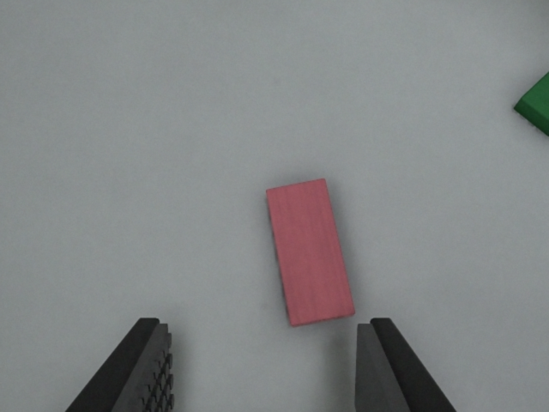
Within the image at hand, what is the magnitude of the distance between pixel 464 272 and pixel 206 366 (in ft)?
0.270

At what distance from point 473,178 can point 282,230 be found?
64mm

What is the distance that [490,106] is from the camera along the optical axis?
6.58 inches

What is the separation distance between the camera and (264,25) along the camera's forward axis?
7.27 inches

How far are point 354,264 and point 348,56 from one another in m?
0.075

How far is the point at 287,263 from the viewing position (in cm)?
14.9

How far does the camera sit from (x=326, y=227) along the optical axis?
0.497ft

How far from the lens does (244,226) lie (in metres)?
0.162

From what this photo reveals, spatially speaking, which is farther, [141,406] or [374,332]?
[374,332]

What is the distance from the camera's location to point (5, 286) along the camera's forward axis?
6.40 inches

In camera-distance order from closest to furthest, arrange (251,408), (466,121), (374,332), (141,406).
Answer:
(141,406), (374,332), (251,408), (466,121)

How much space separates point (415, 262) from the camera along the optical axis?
15.4cm

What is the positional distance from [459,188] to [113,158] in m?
0.116

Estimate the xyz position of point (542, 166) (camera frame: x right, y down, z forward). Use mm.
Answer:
(85, -12, 159)

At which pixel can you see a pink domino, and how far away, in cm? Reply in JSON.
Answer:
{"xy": [289, 210], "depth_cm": 15.4}

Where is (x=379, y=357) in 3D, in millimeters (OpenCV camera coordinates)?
(20, 28, 93)

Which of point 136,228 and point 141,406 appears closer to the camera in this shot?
point 141,406

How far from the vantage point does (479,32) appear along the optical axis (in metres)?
0.176
